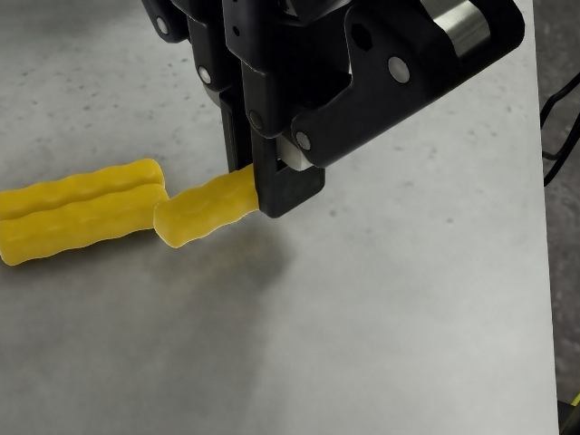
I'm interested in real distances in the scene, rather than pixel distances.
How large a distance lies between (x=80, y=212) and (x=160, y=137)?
52 millimetres

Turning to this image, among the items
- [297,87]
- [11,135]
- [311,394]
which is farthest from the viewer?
[11,135]

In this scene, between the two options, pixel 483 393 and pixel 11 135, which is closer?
pixel 483 393

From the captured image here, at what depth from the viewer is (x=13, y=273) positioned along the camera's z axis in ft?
0.824

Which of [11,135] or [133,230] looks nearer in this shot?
[133,230]

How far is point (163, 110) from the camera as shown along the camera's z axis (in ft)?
0.997

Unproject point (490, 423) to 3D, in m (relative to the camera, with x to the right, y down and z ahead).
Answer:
(0.054, 0.055, 0.225)

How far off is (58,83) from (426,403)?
17.9 centimetres

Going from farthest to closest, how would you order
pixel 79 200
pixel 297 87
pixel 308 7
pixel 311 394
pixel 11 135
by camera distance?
1. pixel 11 135
2. pixel 79 200
3. pixel 311 394
4. pixel 297 87
5. pixel 308 7

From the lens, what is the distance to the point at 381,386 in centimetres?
23.1

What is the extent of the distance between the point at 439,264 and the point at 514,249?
0.084ft

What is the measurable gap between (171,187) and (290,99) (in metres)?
0.087

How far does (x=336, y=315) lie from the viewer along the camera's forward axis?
0.808ft

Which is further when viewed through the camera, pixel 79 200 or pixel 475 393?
pixel 79 200

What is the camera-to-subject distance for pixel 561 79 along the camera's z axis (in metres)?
1.759

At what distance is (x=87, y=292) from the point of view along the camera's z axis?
0.248 meters

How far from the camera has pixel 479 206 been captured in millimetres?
279

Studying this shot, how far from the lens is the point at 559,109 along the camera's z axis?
1.693 m

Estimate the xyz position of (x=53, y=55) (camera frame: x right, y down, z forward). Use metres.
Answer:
(-0.091, -0.062, 0.322)

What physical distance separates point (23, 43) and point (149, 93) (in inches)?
2.33

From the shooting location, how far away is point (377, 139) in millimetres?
299

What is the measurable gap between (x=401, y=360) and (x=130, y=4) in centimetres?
19.5

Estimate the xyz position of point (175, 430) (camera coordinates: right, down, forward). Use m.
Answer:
(-0.030, 0.056, 0.219)
